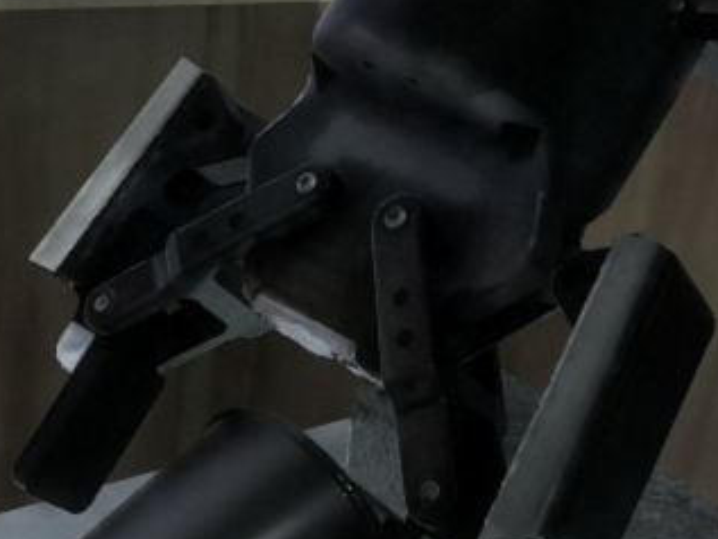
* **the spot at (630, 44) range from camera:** 27.7 centimetres
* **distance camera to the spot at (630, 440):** 25.0 centimetres
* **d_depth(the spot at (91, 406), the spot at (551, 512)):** 7.7 centimetres
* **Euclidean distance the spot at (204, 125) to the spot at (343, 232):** 5.5 centimetres
